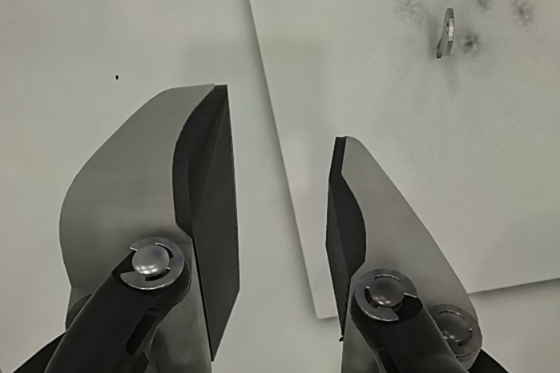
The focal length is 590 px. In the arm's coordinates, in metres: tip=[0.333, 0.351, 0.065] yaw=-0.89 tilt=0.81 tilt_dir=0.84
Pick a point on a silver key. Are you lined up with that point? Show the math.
Silver key: at (448, 26)
Where the gripper would land if lowered straight down: (341, 164)
Offset right in the picture ≈ 0.043 m
Offset up in the picture ≈ 0.056 m
Picture right, in the arm's axes = (cos(yaw), sin(yaw)) = (cos(-0.89), sin(-0.89)) = (0.629, -0.777)
Picture up, in the arm's axes = (-sin(yaw), cos(yaw)) = (0.777, 0.629)
Move = offset right × picture right + offset up × picture up = 0.043 × (0.629, -0.777) + 0.056 × (0.777, 0.629) = (0.071, 0.002) m
New position = tip + move = (0.333, 0.351) + (0.071, 0.002) = (0.404, 0.353) m
Length of the move = √(0.071² + 0.002²) = 0.071 m
Lined up (within 0.02 m)? 0.071 ≥ 0.02, so no
